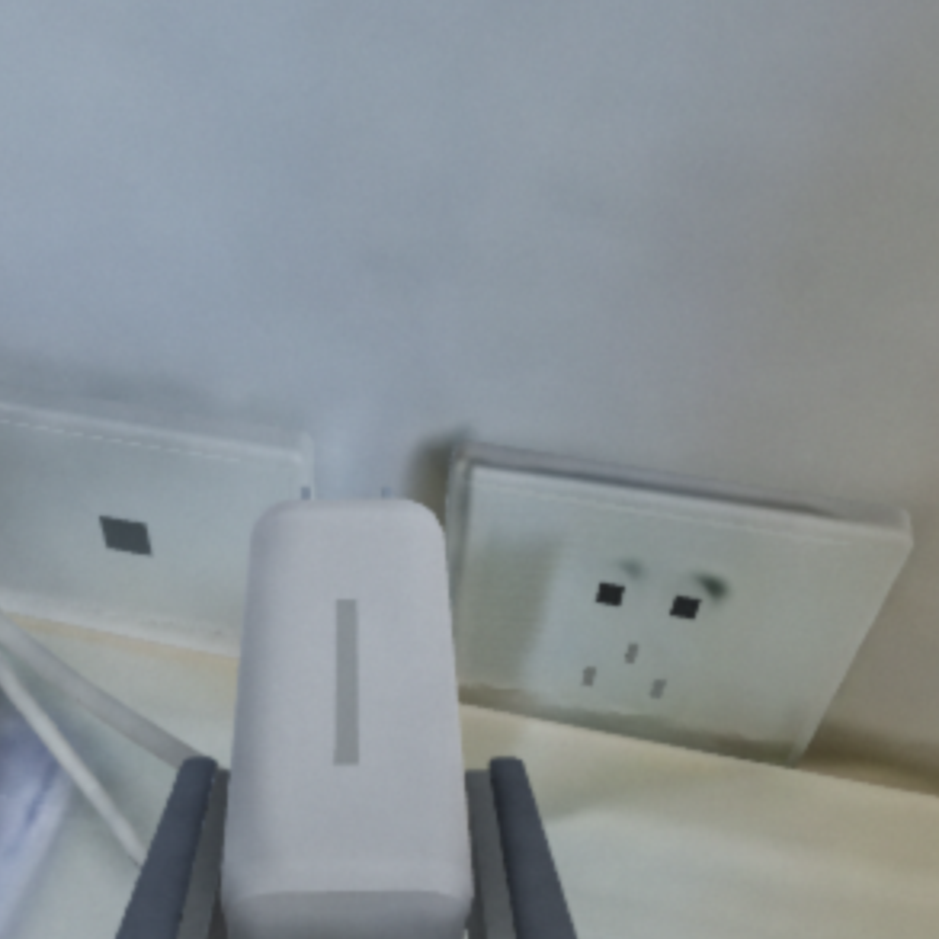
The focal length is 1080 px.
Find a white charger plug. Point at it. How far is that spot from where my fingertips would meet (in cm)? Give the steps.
Where the fingertips would meet: at (352, 823), depth ~ 14.0 cm
White charger plug: at (325, 632), depth ~ 12.9 cm
Ahead = object depth - fingertip depth = 12.9 - 14.0 = -1.1 cm
Right of the fingertips ~ -0.3 cm
Down from the fingertips ~ -2.7 cm
Total distance = sqrt(ahead**2 + right**2 + down**2) = sqrt((-1.1)**2 + (-0.3)**2 + (-2.7)**2) = 2.9 cm
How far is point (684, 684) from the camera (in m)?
0.235
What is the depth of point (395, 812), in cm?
11.3
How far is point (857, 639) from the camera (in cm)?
21.4
